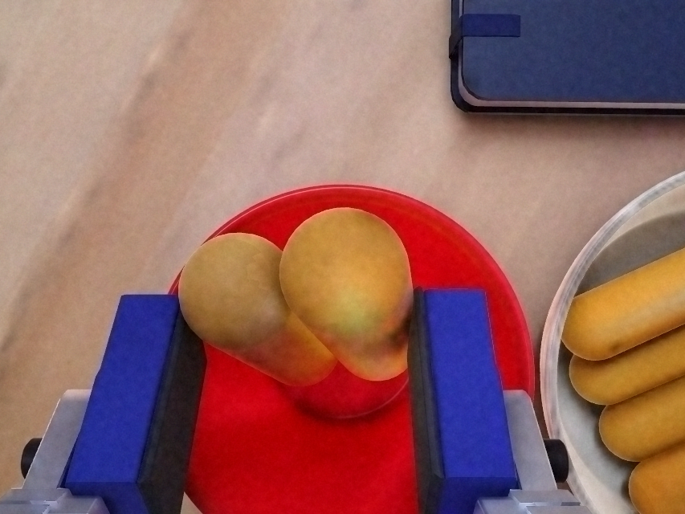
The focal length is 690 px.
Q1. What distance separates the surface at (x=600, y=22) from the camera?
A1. Looks like 20.2 centimeters.

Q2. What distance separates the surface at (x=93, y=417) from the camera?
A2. Looks like 9.7 centimeters.

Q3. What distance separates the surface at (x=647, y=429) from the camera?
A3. Looks like 19.3 centimeters.

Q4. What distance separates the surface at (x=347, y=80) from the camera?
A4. Looks like 22.3 centimeters.

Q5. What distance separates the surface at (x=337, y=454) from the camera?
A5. Looks like 19.0 centimeters.

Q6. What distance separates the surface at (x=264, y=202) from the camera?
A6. Looks like 13.8 centimeters.

